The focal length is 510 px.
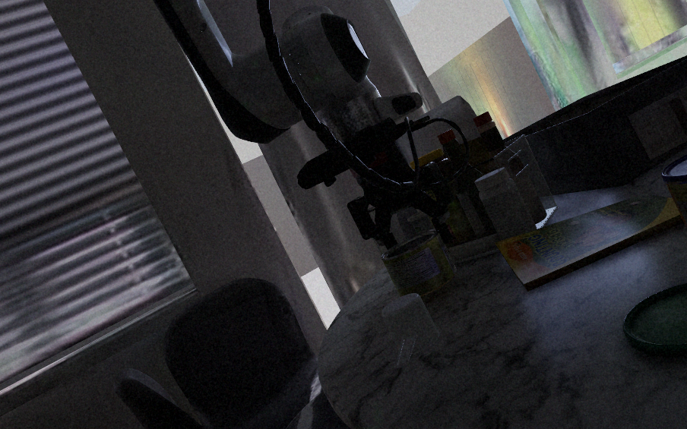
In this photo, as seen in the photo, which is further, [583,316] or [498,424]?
[583,316]

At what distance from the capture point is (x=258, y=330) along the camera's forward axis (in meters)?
1.689

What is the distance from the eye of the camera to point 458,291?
62.8 cm

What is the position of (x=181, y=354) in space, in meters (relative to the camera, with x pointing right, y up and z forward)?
(-0.506, -0.437, 1.609)

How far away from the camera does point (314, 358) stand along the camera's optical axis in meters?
1.636

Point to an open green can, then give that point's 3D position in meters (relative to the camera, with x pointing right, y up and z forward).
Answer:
[431,262], at (0.110, -0.060, 0.629)

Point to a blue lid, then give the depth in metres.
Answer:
[679, 171], 0.437 metres

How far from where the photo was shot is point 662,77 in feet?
2.416

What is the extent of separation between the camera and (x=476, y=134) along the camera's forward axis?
81.6cm

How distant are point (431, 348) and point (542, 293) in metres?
0.123

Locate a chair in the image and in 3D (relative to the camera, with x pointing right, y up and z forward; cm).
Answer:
(160, 424), at (-26.5, -30.4, 74.9)

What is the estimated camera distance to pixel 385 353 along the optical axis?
0.552 metres

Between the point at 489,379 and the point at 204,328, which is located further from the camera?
the point at 204,328

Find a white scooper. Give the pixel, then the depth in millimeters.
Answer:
[414, 323], 506 millimeters

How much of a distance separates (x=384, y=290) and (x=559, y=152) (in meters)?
0.358

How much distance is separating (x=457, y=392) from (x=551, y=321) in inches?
4.22

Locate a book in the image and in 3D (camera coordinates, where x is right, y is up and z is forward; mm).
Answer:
(603, 226), at (292, -14, 561)

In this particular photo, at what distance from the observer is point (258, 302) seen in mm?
1712

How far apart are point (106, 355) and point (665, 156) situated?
1615 millimetres

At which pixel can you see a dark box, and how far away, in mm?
[631,110], 722 mm

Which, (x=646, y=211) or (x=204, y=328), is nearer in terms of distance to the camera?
(x=646, y=211)

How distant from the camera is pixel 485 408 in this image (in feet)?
1.171

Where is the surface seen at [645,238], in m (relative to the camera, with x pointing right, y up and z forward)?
(0.302, -0.024, 0.496)
